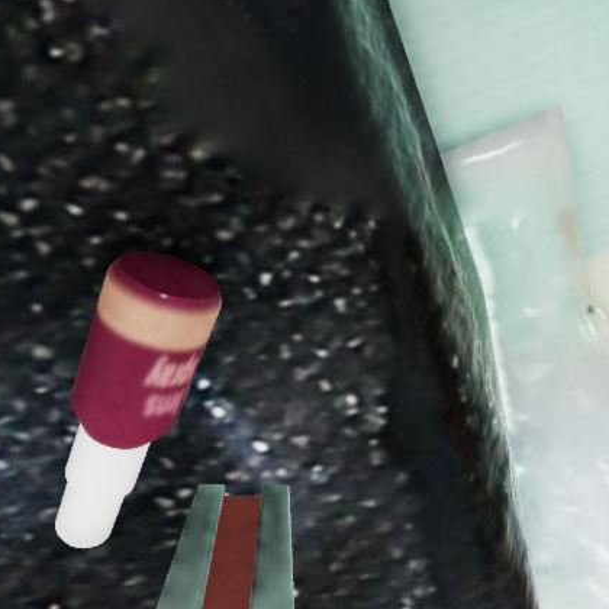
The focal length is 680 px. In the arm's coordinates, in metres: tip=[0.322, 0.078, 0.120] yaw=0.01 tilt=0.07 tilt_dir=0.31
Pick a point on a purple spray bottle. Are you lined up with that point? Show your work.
Purple spray bottle: at (166, 344)
Going straight down, the gripper lands at: (255, 294)
Gap right in the image ≈ -0.022 m
Gap up in the image ≈ -0.002 m
Image right, in the arm's axes = (cos(yaw), sin(yaw)) = (cos(0.01), sin(0.01)) = (1.000, 0.010)
Image up, in the arm's axes = (-sin(yaw), cos(yaw)) = (-0.010, 1.000)
Move = gap right * image right + gap up * image up = -0.022 * (1.000, 0.010) + (-0.002) * (-0.010, 1.000) = (-0.022, -0.002) m
New position = tip + move = (0.322, 0.078) + (-0.022, -0.002) = (0.300, 0.076) m
Distance to move = sqrt((-0.022)^2 + (-0.002)^2) = 0.022 m
Lined up (within 0.02 m)? 0.022 >= 0.02, so no
